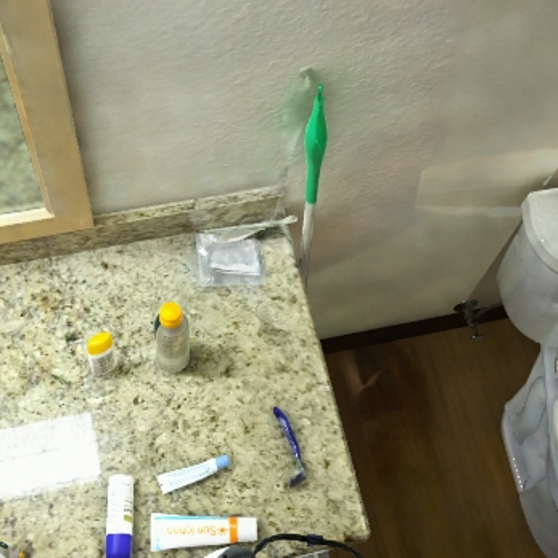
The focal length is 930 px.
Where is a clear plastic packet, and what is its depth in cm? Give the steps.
Location: (250, 270)
Edges: (198, 259), (262, 259)
Size in pixels = 262 − 198 = 64 px
Real size ≈ 10.6 cm
Distance = focal length × real size ÷ size in pixels = 930 × 10.6 ÷ 64 = 154.0 cm
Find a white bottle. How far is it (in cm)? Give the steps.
Location: (124, 500)
Edges: (119, 474), (119, 532)
Size in pixels = 532 − 474 = 58 px
Real size ≈ 8.2 cm
Distance = focal length × real size ÷ size in pixels = 930 × 8.2 ÷ 58 = 131.5 cm
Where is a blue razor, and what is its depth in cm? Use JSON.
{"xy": [290, 436], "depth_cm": 142.6}
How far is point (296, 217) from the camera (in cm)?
159.2
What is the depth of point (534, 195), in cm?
169.1
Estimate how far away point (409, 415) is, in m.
2.33
